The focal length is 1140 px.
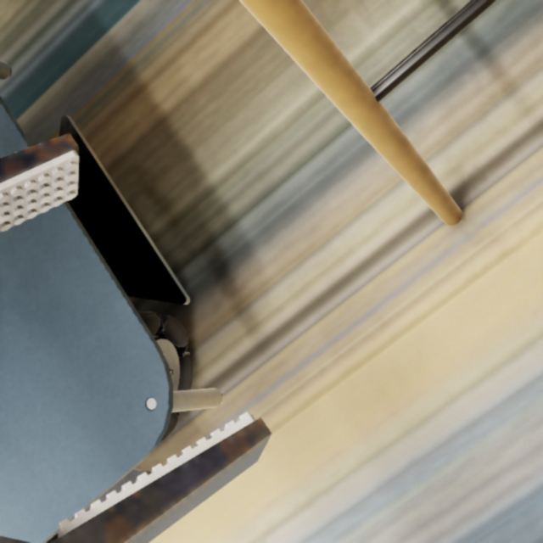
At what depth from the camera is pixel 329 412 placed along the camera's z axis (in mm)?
1249

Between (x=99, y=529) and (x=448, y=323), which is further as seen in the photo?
(x=448, y=323)

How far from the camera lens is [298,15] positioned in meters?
0.796

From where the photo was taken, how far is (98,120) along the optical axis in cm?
140.5

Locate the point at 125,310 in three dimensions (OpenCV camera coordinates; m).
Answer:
(-0.137, 0.037, 1.074)

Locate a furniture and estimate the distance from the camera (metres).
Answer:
[305,37], 0.816 metres

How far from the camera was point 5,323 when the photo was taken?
1.137m

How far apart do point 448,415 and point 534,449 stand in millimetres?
94

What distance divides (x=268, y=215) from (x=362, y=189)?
11.7 cm

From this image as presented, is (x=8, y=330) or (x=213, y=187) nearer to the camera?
(x=8, y=330)

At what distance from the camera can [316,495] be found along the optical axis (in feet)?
4.102

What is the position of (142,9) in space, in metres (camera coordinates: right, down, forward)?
(-0.157, -0.317, 1.385)

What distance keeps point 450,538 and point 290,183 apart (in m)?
0.421

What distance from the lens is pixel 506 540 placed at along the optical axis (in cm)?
115.6

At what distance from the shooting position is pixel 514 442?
1.157m

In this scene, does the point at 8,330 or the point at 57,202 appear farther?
the point at 8,330

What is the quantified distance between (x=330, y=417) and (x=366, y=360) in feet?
0.246

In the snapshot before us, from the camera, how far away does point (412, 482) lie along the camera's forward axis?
1203mm
